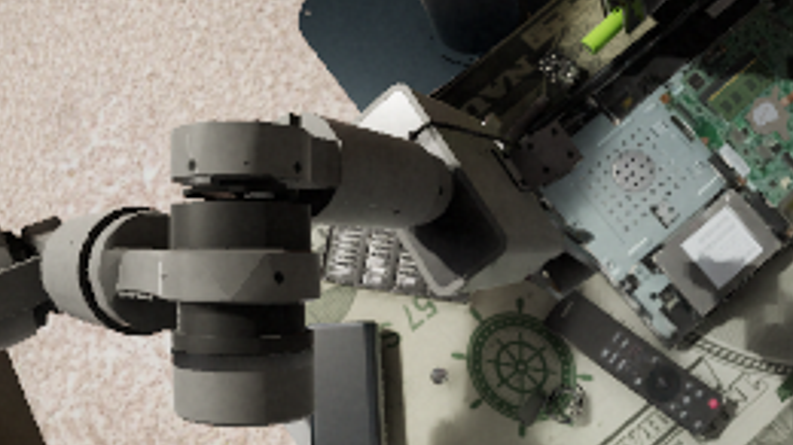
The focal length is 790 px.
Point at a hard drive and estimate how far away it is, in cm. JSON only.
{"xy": [745, 236], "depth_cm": 66.9}
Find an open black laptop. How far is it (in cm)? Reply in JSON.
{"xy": [626, 205], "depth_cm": 70.4}
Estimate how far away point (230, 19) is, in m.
1.777
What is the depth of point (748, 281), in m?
0.678
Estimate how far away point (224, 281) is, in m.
0.215
